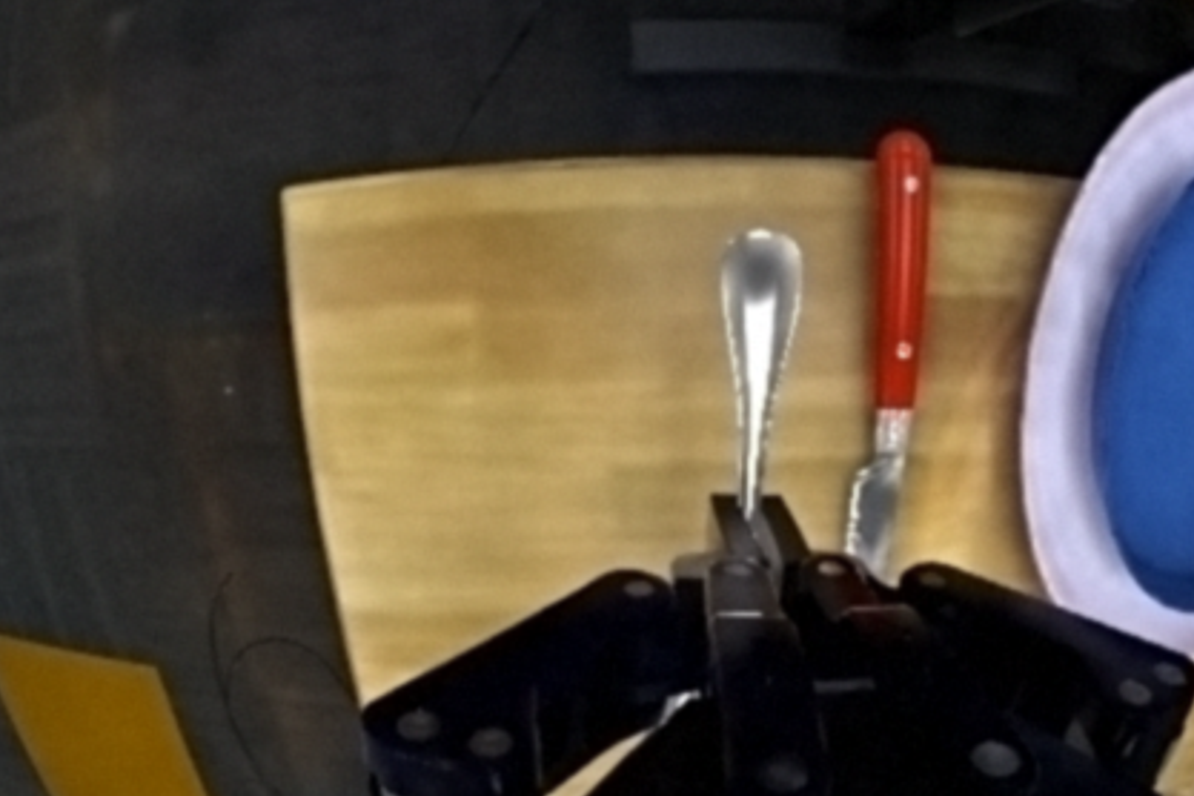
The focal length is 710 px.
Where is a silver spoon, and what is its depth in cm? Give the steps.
Location: (754, 307)
Opposite edges: (761, 232), (761, 483)
Apparent span = 483 - 232 = 251 px
Physical span: about 5.6 cm
Distance from the camera = focal length * physical span / apparent span = 710 * 5.6 / 251 = 15.8 cm
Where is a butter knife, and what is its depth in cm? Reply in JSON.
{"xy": [906, 282], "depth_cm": 19.6}
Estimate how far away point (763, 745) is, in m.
0.073
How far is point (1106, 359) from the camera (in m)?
0.193
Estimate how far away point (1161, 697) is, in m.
0.077
